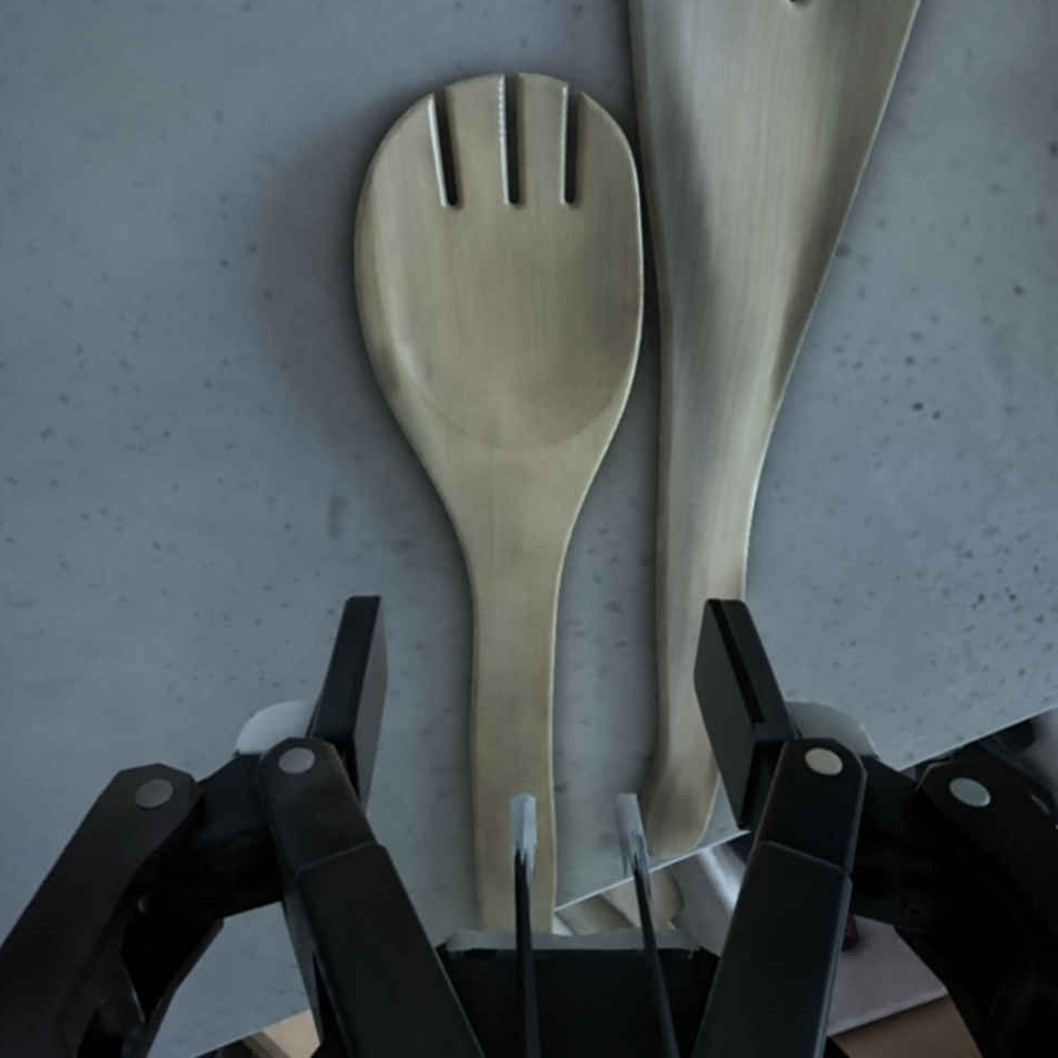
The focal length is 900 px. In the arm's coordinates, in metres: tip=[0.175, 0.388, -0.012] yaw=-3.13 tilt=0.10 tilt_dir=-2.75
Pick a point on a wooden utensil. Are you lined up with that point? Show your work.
Wooden utensil: at (729, 86)
Going straight down, the gripper lands at: (516, 511)
Error right in the image ≈ 0.041 m
Error up in the image ≈ 0.094 m
Image right, in the arm's axes = (cos(yaw), sin(yaw)) = (cos(-3.13), sin(-3.13)) = (-1.000, -0.012)
Image up, in the arm's axes = (-sin(yaw), cos(yaw)) = (0.012, -1.000)
Move = error right · image right + error up · image up = 0.041 · (-1.000, -0.012) + 0.094 · (0.012, -1.000) = (-0.040, -0.094) m
Target = tip + move = (0.175, 0.388) + (-0.040, -0.094) = (0.135, 0.294) m
Distance to move = √((-0.040)² + (-0.094)²) = 0.102 m
Lined up (within 0.02 m)? 0.102 ≥ 0.02, so no
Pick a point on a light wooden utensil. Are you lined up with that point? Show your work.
Light wooden utensil: at (454, 358)
Going straight down, the gripper lands at: (516, 511)
Error right in the image ≈ -0.015 m
Error up in the image ≈ 0.039 m
Image right, in the arm's axes = (cos(yaw), sin(yaw)) = (cos(-3.13), sin(-3.13)) = (-1.000, -0.012)
Image up, in the arm's axes = (-sin(yaw), cos(yaw)) = (0.012, -1.000)
Move = error right · image right + error up · image up = -0.015 · (-1.000, -0.012) + 0.039 · (0.012, -1.000) = (0.015, -0.039) m
Target = tip + move = (0.175, 0.388) + (0.015, -0.039) = (0.190, 0.349) m
Distance to move = √(0.015² + (-0.039)²) = 0.042 m
Lined up (within 0.02 m)? 0.042 ≥ 0.02, so no
